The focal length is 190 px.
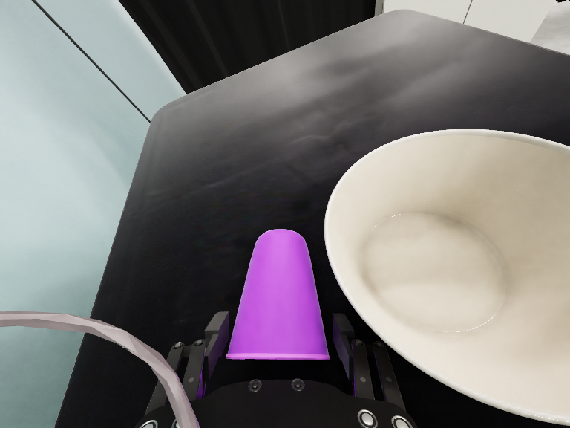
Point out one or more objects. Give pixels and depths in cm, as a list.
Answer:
- purple cup (271, 298): 11.3 cm

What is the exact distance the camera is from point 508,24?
1085 mm

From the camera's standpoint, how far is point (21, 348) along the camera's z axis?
0.34m

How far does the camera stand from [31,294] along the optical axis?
14.59 inches

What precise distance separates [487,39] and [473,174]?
0.29 meters

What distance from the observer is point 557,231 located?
10.2cm

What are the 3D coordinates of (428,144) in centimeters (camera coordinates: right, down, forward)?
(9.4, -4.5, 12.4)

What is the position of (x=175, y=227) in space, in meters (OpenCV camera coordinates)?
(-0.142, 0.018, 0.247)

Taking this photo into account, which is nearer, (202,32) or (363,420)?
(363,420)

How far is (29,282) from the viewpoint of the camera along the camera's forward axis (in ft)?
1.22

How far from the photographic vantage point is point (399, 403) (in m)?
0.07

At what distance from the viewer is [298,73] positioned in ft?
1.20

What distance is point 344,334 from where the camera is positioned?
0.11 m

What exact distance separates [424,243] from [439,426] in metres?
0.11

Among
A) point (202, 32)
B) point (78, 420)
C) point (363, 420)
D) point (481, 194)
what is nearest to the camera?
point (363, 420)

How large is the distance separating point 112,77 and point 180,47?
0.57 metres

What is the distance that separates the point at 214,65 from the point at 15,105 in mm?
1005

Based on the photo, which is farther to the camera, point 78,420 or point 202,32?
point 202,32
